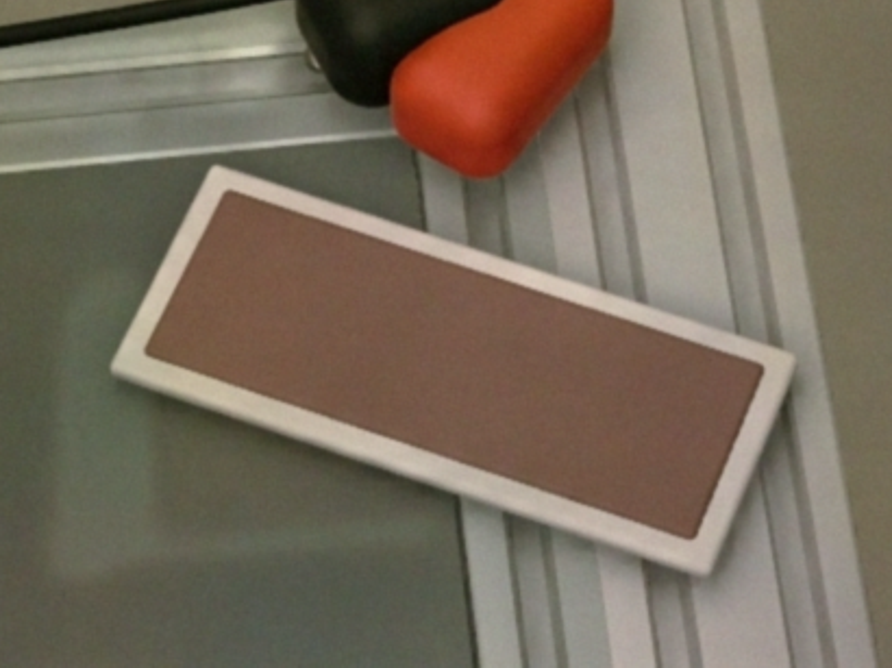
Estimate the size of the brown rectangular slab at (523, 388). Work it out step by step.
Real size ≈ 14.9 cm
Endpoints: (161, 265), (754, 468)
Size in the image = √((754 - 161)² + (468 - 265)²) = 627 px
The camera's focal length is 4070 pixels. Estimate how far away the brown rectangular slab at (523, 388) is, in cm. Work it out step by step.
Distance from the camera = focal length · real size / size in the image = 4070 · 14.9 / 627 = 96.7 cm
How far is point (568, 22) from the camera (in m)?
0.97
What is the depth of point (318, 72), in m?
1.00
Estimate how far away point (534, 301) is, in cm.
95.7
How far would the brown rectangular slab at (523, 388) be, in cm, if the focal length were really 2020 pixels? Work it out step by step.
Distance from the camera = focal length · real size / size in the image = 2020 · 14.9 / 627 = 48.0 cm
